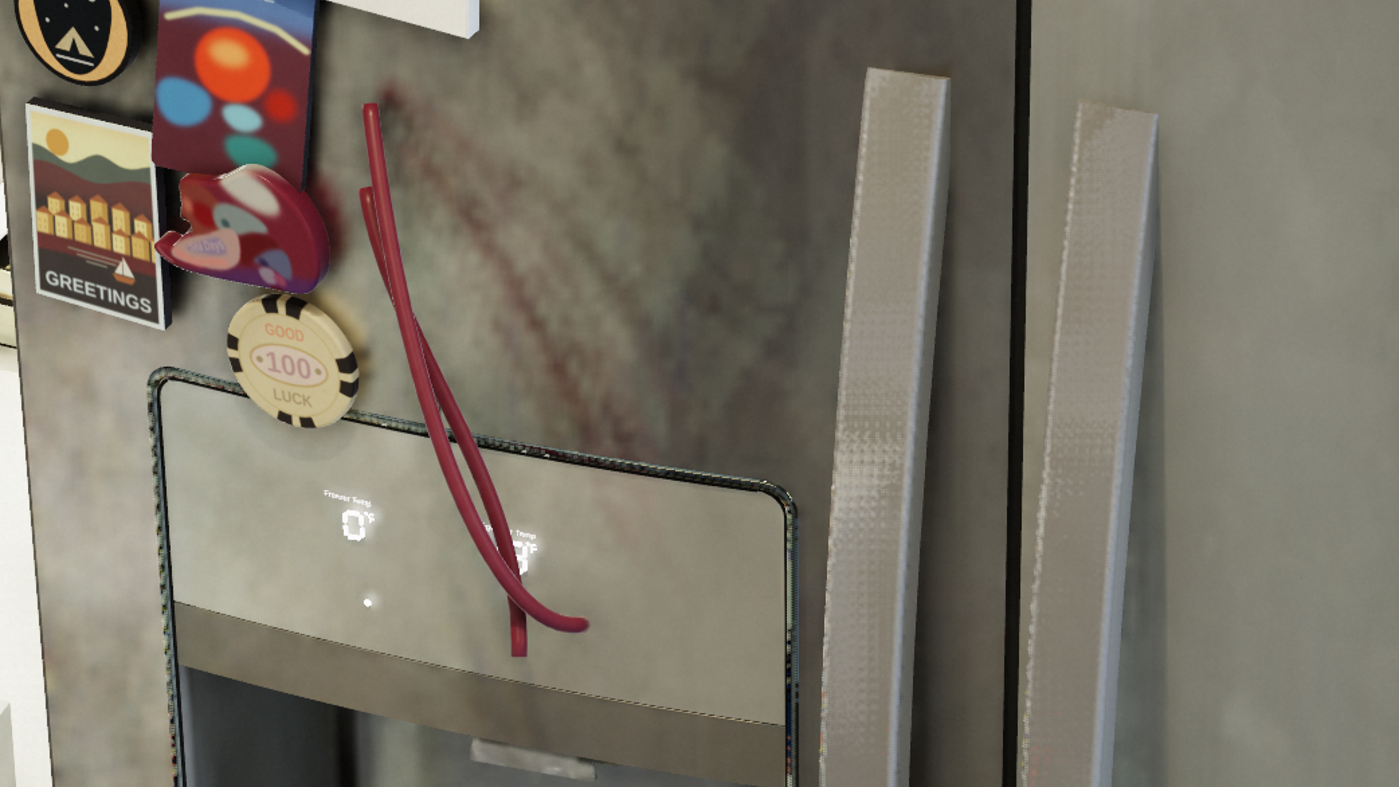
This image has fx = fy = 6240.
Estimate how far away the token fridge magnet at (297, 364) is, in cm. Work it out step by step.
Physical span ≈ 6.1 cm
Opposite edges: (240, 307), (344, 412)
Span in pixels = √((344 - 240)² + (412 - 307)²) = 148 px
Depth = focal length × physical span / span in pixels = 6240 × 6.1 / 148 = 257.2 cm
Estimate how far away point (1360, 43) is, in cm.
233.4
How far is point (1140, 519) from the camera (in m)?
2.491
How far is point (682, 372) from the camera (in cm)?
252.8
